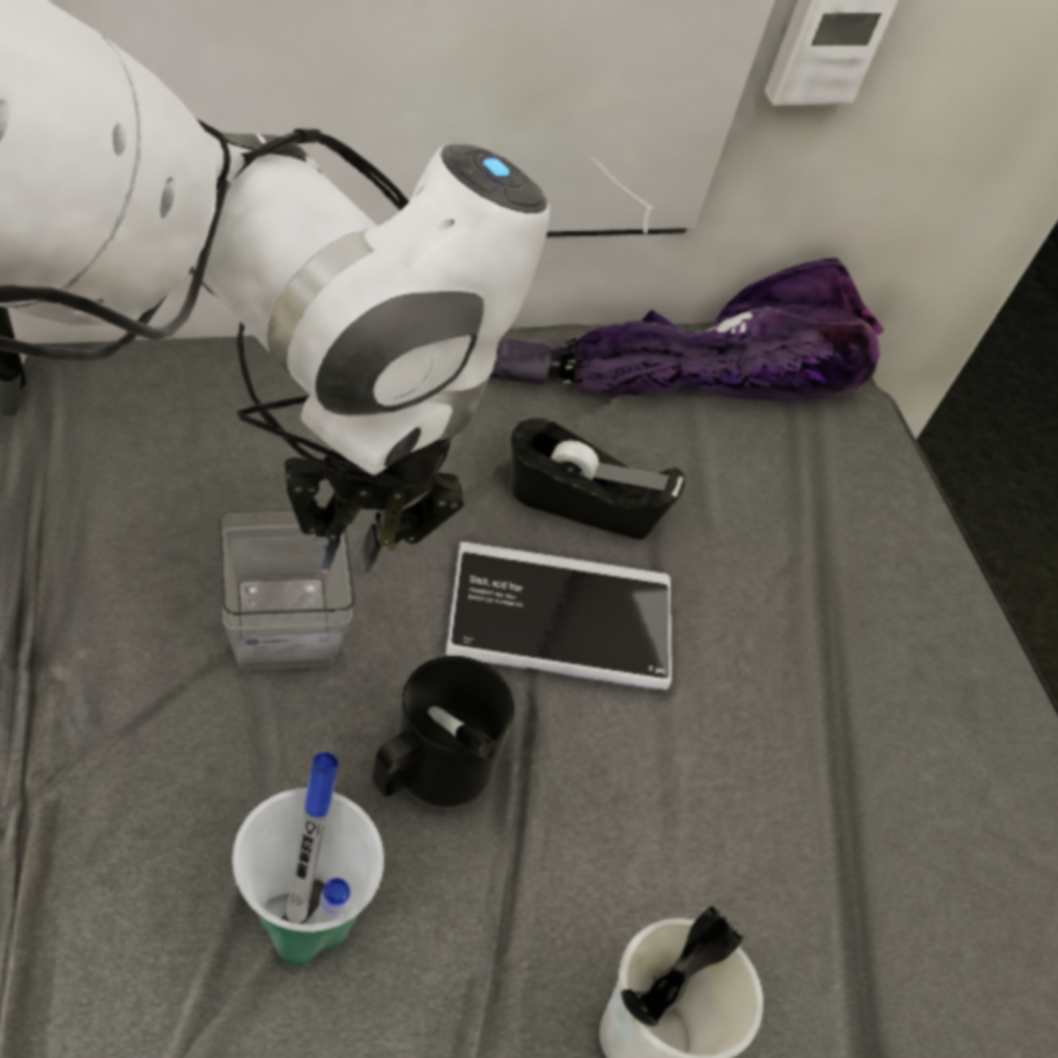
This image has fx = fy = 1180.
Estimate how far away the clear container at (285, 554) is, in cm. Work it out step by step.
Real span ≈ 10.1 cm
Edge pixels: (221, 569), (349, 564)
Span in pixels = √((349 − 221)² + (569 − 564)²) = 128 px
Depth = focal length × real span / span in pixels = 1180 × 10.1 / 128 = 93.1 cm
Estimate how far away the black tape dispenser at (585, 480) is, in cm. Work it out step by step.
Real span ≈ 14.9 cm
Edge pixels: (511, 452), (667, 511)
Span in pixels = √((667 − 511)² + (511 − 452)²) = 167 px
Depth = focal length × real span / span in pixels = 1180 × 14.9 / 167 = 105.3 cm
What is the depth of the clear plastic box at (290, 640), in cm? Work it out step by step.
Real span ≈ 9.1 cm
Edge pixels: (229, 640), (343, 640)
Span in pixels = 343 − 229 = 114 px
Depth = focal length × real span / span in pixels = 1180 × 9.1 / 114 = 94.2 cm
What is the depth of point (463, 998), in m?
0.839
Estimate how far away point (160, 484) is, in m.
1.097
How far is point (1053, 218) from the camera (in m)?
1.232
